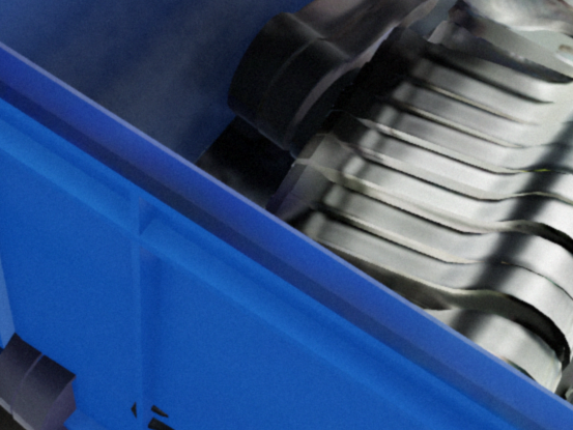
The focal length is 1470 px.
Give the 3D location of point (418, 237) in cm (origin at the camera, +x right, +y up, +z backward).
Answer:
(5.6, -1.0, -62.4)

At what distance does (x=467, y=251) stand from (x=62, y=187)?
9.00 inches

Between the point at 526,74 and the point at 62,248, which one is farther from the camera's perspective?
the point at 526,74

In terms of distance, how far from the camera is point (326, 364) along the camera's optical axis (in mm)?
424

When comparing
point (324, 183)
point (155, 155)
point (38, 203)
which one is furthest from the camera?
point (324, 183)

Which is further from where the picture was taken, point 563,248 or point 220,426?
point 563,248

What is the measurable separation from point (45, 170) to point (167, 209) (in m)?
0.056

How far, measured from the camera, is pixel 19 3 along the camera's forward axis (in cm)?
48.1

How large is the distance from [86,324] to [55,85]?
16.5 cm

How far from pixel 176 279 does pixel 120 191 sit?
0.153 feet

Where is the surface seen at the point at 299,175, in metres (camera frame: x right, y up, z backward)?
(0.006, 0.017, -0.641)

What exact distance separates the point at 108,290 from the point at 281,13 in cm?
24.9

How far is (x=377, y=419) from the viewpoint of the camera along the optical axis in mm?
463

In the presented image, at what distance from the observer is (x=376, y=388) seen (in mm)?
419

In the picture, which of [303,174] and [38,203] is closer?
[38,203]

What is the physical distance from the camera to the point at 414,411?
417mm

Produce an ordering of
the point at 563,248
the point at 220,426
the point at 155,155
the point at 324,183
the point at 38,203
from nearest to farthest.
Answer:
the point at 155,155
the point at 38,203
the point at 220,426
the point at 563,248
the point at 324,183

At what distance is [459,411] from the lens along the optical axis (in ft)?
1.363

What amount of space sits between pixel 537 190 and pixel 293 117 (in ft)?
0.456

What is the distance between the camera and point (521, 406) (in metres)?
0.381

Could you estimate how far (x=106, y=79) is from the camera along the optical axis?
57.8 centimetres

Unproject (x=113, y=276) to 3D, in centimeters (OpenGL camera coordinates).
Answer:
(-5.9, -2.1, -50.2)

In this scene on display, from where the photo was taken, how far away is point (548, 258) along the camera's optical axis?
0.598 metres
